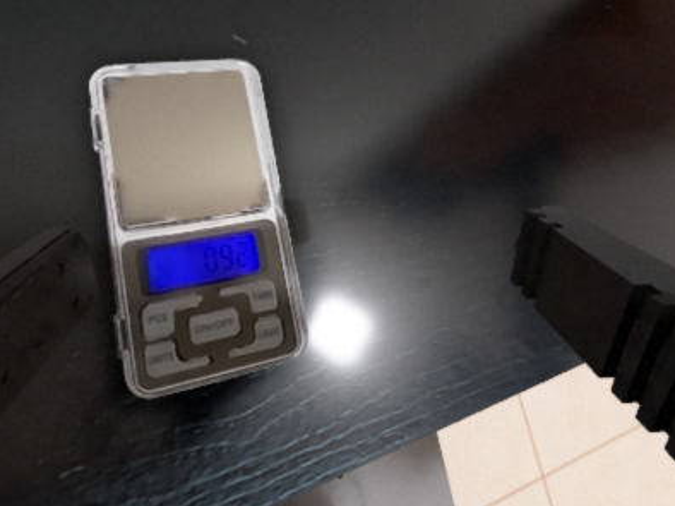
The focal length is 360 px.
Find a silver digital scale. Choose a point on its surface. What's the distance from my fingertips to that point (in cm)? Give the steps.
Where the fingertips would meet: at (309, 255), depth ≈ 7.0 cm
Silver digital scale: at (235, 299), depth ≈ 12.5 cm
Ahead = object depth − fingertip depth = 12.5 − 7.0 = 5.5 cm
Right of the fingertips ≈ -2.6 cm
Down from the fingertips ≈ 2.3 cm
Straight-line distance = √(ahead² + right² + down²) = √(5.5² + (-2.6)² + 2.3²) = 6.5 cm
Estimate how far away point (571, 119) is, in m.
0.199
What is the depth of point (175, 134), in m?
0.129
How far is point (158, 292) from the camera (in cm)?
11.9
